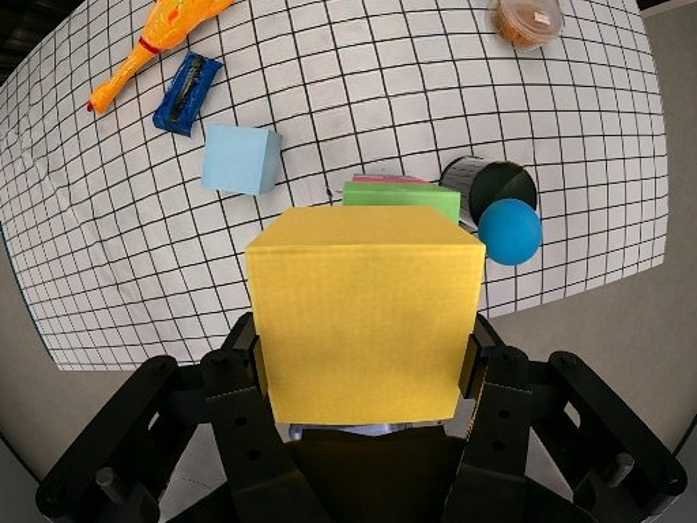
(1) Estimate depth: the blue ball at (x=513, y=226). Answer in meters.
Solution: 0.237 m.
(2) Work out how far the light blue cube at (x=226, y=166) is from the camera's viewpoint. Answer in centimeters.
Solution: Somewhere near 30.7 cm.
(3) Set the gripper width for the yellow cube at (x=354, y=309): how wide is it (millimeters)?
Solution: 70 mm wide.
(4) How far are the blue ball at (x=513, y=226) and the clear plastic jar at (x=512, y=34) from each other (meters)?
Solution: Roughly 0.266 m in a straight line.
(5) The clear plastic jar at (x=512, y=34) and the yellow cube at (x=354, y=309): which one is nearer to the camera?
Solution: That's the yellow cube.
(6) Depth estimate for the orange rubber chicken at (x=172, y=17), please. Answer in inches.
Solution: 10.1 in from the camera.
